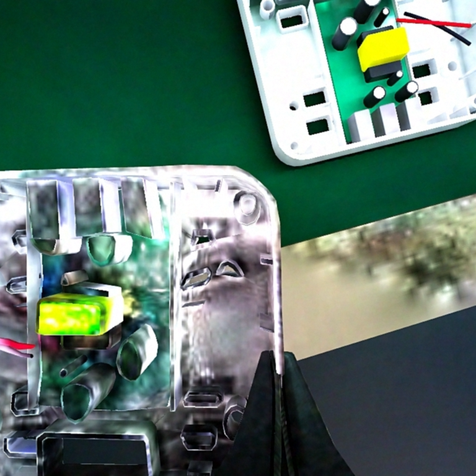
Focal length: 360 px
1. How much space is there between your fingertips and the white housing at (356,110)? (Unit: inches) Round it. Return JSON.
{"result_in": 5}
